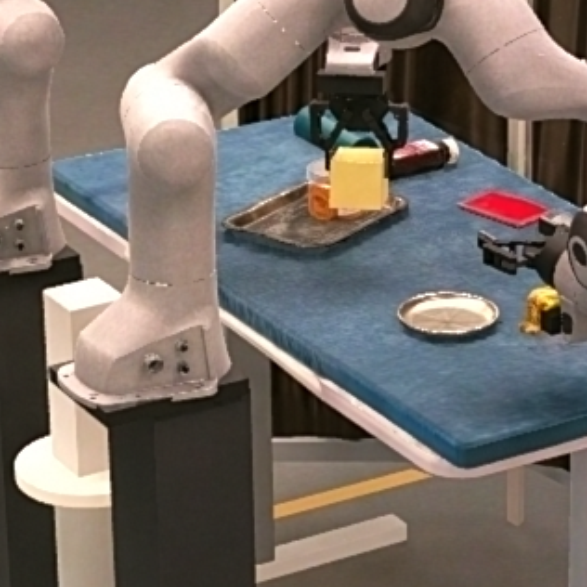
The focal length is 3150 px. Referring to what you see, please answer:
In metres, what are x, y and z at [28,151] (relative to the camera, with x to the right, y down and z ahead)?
(-0.367, -0.197, 4.367)

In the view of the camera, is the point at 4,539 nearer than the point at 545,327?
No

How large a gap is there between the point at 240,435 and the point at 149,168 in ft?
1.38

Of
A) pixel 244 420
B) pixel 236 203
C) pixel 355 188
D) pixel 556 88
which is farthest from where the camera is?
pixel 236 203

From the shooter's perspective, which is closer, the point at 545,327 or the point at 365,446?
the point at 545,327

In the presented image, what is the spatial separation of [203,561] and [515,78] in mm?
783

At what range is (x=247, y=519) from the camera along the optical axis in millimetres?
4113

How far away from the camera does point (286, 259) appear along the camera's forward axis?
14.591 feet

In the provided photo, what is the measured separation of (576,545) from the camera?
13.721 ft

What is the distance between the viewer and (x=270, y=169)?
4.78 m

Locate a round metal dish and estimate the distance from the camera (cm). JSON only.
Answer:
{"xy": [417, 314], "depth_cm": 424.7}

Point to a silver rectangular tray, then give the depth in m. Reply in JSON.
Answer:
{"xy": [294, 229], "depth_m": 4.548}

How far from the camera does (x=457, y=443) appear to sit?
3.88 metres

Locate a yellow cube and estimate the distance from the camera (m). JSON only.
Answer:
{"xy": [355, 188], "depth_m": 4.331}

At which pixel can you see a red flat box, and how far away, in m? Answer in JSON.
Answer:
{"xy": [496, 207], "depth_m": 4.601}

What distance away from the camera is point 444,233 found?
14.854 ft

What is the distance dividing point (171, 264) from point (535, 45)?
1.765ft

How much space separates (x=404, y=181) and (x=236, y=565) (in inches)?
32.70

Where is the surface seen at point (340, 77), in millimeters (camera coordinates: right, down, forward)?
(64, -290, 4233)

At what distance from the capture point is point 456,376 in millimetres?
4063

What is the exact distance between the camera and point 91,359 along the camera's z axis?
156.59 inches
